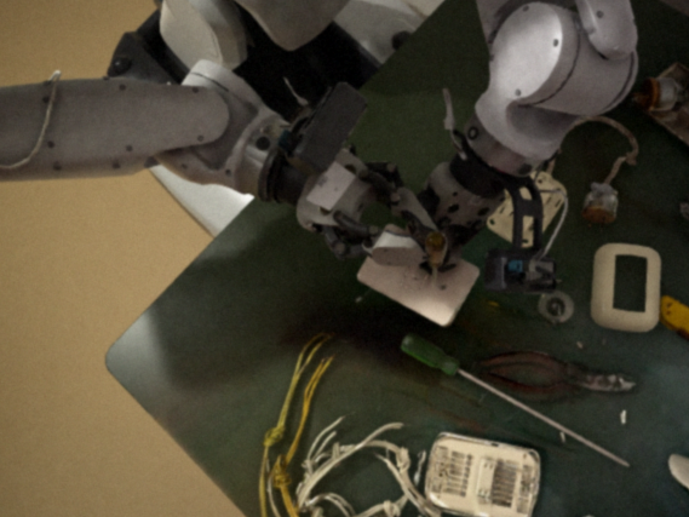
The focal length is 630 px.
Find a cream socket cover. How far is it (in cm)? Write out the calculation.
Pixel: (598, 314)
Edge pixels: (623, 330), (628, 244)
Apparent size = sqrt((628 - 623)^2 + (330 - 244)^2) = 86 px
Physical size: about 9.2 cm
Distance = focal length * physical size / apparent size = 630 * 9.2 / 86 = 67.4 cm
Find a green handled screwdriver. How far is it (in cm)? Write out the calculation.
Pixel: (449, 366)
Edge pixels: (403, 339), (629, 465)
Apparent size = sqrt((629 - 403)^2 + (465 - 339)^2) = 259 px
Physical size: about 25.4 cm
Distance = focal length * physical size / apparent size = 630 * 25.4 / 259 = 61.8 cm
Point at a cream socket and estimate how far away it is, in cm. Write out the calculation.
Pixel: (494, 488)
Edge pixels: (427, 468), (537, 492)
Apparent size = sqrt((537 - 427)^2 + (492 - 468)^2) = 113 px
Physical size: about 11.2 cm
Distance = focal length * physical size / apparent size = 630 * 11.2 / 113 = 62.4 cm
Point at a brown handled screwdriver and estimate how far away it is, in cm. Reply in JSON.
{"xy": [440, 245], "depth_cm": 51.1}
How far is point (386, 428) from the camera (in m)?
0.657
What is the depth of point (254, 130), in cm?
55.2
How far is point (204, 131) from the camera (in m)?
0.555
